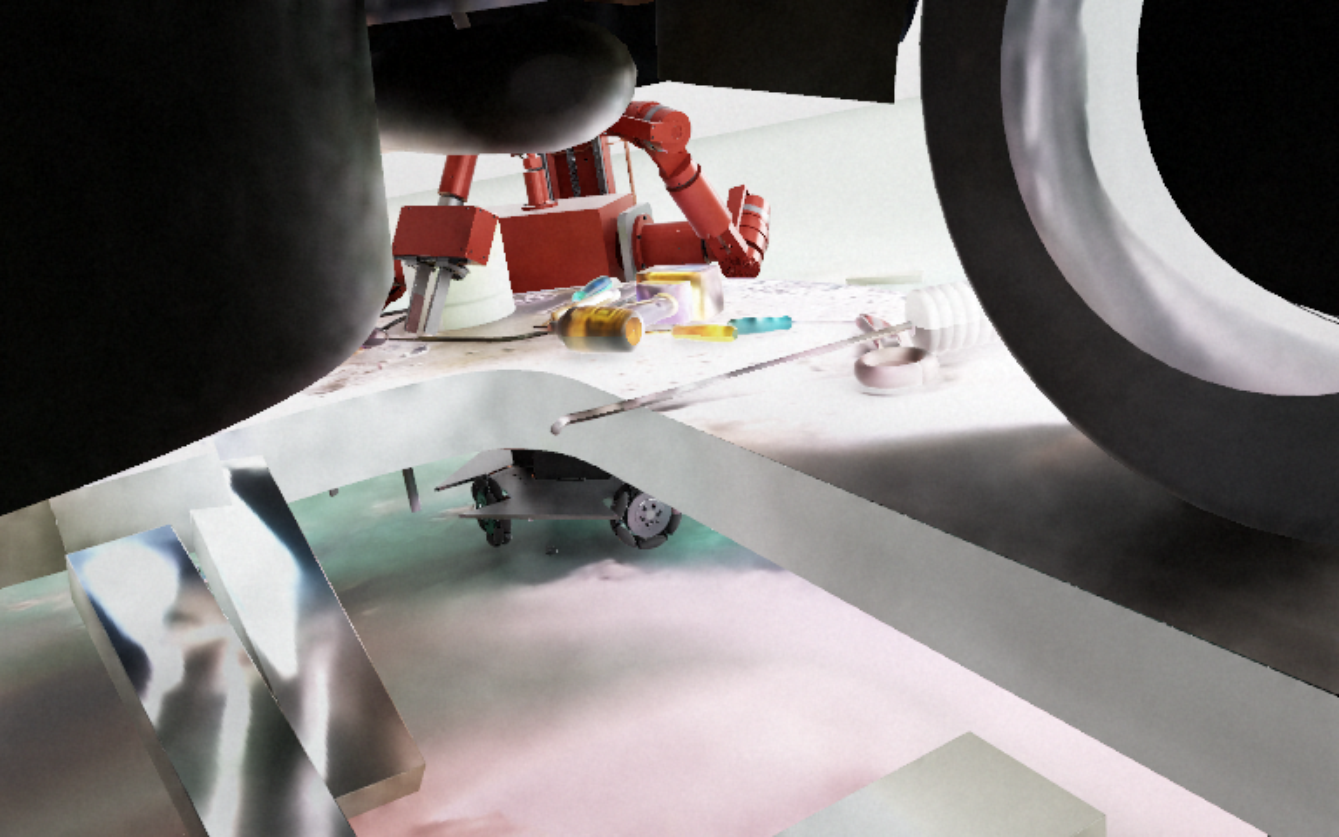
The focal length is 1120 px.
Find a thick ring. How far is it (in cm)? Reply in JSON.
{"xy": [870, 370], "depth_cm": 115.5}
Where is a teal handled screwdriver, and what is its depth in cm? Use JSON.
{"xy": [755, 326], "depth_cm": 143.1}
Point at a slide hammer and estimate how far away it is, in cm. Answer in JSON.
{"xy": [958, 307], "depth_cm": 121.0}
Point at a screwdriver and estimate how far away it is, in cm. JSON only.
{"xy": [712, 332], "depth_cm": 141.7}
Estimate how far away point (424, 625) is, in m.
1.952
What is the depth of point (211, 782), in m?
1.038
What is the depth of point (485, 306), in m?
1.723
